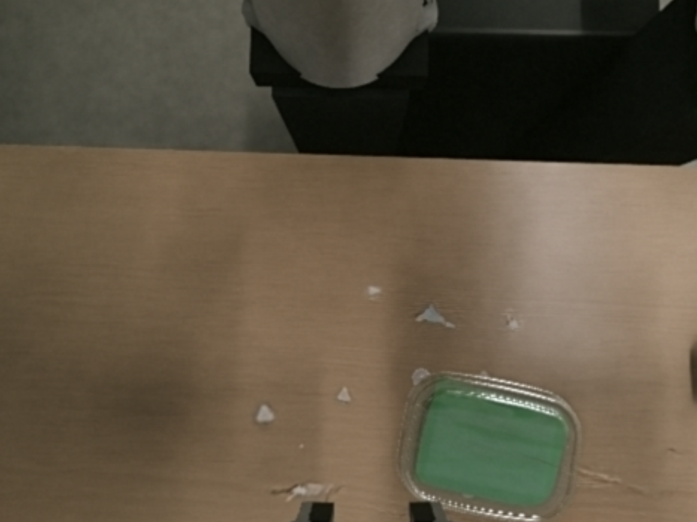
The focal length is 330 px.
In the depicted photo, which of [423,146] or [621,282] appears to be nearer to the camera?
[621,282]

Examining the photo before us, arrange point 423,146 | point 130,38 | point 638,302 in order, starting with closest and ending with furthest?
1. point 638,302
2. point 423,146
3. point 130,38

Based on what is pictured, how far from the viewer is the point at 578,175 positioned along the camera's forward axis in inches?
12.61

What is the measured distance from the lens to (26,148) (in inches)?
13.78

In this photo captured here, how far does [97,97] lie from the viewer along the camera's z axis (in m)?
1.150

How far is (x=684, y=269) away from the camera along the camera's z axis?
0.308 meters

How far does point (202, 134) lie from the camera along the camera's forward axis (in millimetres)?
1123

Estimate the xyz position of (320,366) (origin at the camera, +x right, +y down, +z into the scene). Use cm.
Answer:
(-2.5, 10.3, 31.9)

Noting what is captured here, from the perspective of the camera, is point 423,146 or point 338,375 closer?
point 338,375

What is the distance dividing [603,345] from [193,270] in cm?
40.9

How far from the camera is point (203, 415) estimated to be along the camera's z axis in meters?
0.321

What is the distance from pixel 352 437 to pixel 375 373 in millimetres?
64

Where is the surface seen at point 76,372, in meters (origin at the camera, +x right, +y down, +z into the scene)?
(-0.258, 0.108, 0.331)

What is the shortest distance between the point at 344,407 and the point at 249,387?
9.3 centimetres

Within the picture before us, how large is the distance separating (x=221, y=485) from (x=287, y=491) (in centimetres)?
6.2

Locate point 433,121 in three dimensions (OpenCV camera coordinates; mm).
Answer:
(176, -279, 659)

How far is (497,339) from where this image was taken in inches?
12.30

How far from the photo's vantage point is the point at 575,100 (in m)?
0.532

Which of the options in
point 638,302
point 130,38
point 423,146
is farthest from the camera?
point 130,38

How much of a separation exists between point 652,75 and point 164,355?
63.5 centimetres

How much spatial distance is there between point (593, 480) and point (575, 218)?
0.834 ft

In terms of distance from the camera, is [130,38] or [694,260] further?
[130,38]

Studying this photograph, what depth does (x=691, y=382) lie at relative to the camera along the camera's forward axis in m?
0.300
